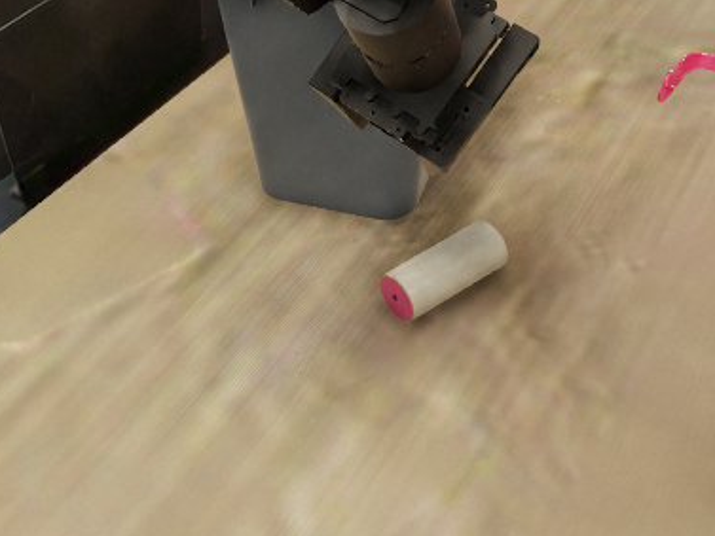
wondering how long the white lint roller refill is
Round it. -> approx. 0.11 metres
Looking at this photo, what's the depth of the white lint roller refill? Round it. -> approx. 0.72 metres
how wide would u say the white lint roller refill is
Round it. -> approx. 0.04 metres
